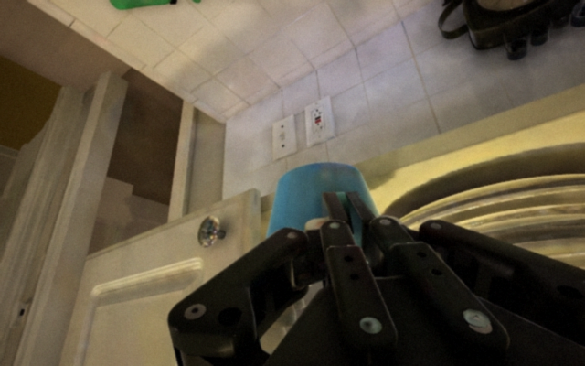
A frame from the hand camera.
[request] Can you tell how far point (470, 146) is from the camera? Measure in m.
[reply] 0.227 meters.
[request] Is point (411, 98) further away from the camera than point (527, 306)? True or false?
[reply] True.
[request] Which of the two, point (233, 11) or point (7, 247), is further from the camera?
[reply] Point (7, 247).
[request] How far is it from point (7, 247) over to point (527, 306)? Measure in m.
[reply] 2.063 meters.
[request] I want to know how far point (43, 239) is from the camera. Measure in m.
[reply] 1.558 meters.
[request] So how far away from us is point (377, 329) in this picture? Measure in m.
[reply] 0.069 meters.
